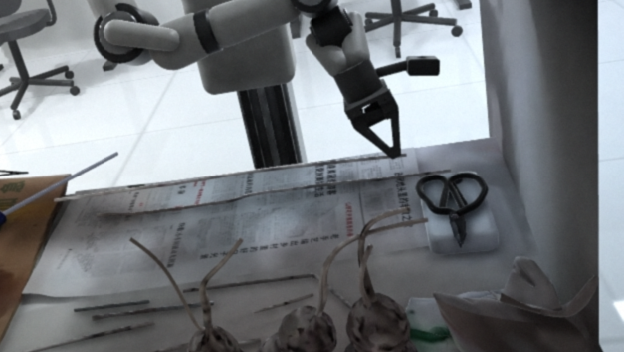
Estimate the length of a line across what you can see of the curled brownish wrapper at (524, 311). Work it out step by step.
Actual span ≈ 11.4 cm
Edge pixels: (438, 311), (579, 311)
Span in the image = 579 - 438 = 141 px
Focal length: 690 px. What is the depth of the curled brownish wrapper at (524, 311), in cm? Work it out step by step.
Distance = focal length × actual span / span in the image = 690 × 11.4 / 141 = 55.8 cm
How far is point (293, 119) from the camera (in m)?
1.377
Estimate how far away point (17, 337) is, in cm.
83.9
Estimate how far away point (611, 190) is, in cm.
208.9
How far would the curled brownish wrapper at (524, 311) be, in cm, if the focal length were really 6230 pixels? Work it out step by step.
Distance = focal length × actual span / span in the image = 6230 × 11.4 / 141 = 503.7 cm
